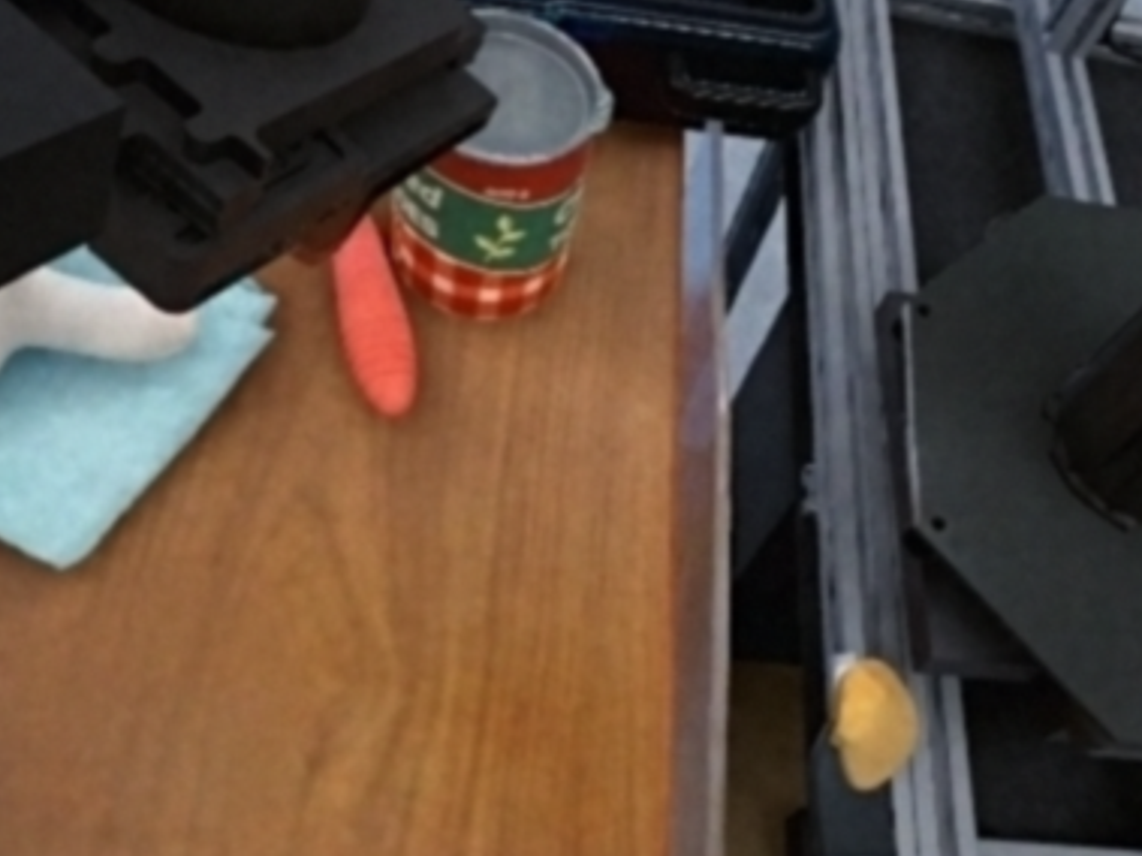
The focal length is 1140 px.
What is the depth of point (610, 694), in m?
0.36
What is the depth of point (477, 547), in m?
0.38
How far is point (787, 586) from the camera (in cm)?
79.5
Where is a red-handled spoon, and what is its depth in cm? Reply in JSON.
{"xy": [387, 330], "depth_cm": 38.5}
